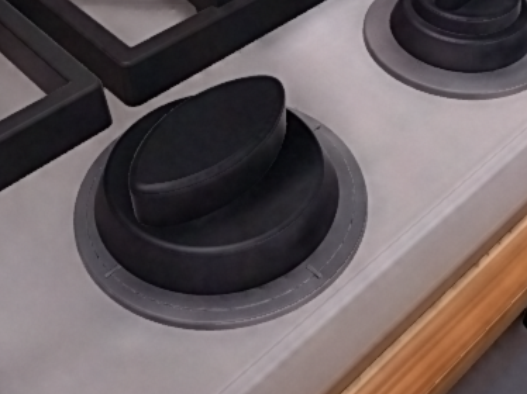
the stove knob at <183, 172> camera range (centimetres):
15
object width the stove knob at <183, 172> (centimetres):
5
